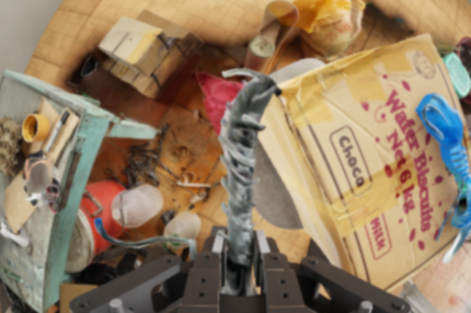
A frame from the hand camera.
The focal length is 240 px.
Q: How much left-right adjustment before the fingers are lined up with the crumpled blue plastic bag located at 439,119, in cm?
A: 24.4 to the right
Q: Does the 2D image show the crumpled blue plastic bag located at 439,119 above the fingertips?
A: yes
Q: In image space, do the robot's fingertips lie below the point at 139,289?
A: no
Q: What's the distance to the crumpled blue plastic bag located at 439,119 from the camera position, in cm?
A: 20.2
